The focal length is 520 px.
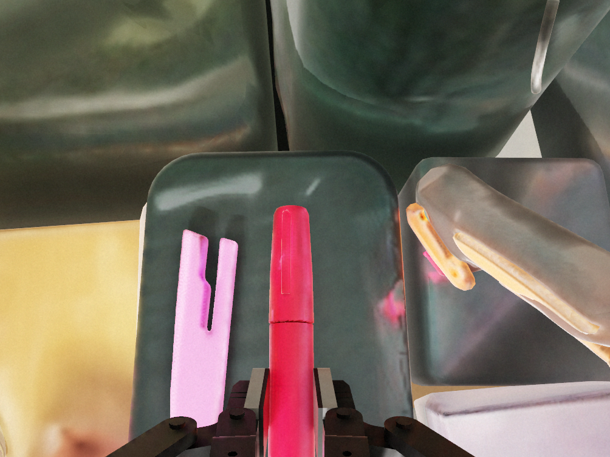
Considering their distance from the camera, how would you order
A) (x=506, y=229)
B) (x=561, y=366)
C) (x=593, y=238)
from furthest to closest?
(x=593, y=238) → (x=561, y=366) → (x=506, y=229)

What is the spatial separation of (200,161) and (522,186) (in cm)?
19.6

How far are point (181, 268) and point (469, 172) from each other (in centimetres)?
15.9

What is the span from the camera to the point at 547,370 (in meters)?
0.293

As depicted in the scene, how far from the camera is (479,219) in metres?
0.241

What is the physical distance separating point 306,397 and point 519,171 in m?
0.206

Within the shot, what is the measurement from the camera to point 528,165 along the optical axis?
0.329 m

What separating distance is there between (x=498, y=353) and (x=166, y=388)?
7.13 inches

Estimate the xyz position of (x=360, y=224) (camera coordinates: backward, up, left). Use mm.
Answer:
(-292, 2, -31)

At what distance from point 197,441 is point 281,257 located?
0.276 feet

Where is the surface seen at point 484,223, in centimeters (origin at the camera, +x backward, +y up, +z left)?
(-23.8, 0.2, -8.1)

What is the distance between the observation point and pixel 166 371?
0.886 ft

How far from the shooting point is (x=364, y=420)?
0.263 metres

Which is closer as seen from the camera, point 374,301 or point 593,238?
point 374,301

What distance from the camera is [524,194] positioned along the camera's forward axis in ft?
1.059

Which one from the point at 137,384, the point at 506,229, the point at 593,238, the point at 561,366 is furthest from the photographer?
the point at 593,238

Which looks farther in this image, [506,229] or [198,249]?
[198,249]

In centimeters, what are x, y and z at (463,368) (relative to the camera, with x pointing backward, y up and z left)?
(-29.1, -7.7, -8.7)

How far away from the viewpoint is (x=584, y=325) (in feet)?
0.604

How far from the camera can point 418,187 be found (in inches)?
11.21

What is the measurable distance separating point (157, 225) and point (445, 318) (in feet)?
0.561

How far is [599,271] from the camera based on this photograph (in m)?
0.189

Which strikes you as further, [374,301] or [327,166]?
[327,166]
